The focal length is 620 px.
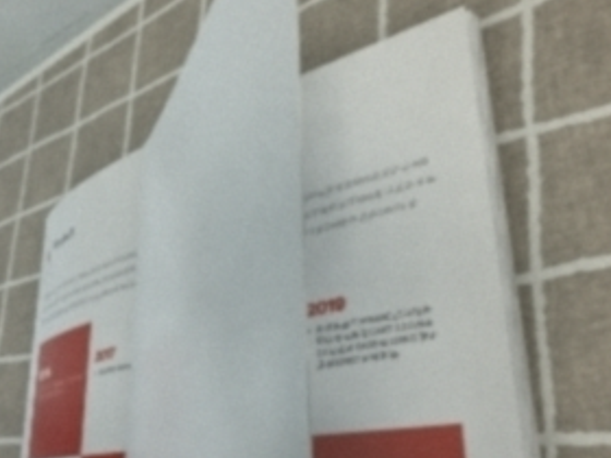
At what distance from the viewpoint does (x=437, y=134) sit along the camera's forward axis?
0.566 ft

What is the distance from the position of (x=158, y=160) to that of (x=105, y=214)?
0.043m

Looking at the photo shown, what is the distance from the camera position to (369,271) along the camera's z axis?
168mm

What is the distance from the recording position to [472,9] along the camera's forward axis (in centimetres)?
19.1

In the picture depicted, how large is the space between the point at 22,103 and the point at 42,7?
6.1cm

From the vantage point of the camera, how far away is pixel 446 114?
0.173 m

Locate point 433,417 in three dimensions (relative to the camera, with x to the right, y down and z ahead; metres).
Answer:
(0.031, 0.045, 0.145)

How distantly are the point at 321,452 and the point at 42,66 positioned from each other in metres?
0.300

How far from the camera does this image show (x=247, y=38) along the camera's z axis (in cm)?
14.4

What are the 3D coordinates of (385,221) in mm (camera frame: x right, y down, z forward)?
(22, -1, 171)

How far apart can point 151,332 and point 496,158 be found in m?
0.112

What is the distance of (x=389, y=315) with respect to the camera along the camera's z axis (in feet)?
0.527

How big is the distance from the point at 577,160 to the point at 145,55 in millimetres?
209

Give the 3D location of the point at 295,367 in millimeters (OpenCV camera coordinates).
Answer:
(-2, 22, 96)

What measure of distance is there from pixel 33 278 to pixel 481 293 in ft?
0.758

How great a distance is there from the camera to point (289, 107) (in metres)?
0.116

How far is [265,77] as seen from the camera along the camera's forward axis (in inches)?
5.12

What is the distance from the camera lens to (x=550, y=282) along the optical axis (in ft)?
0.493
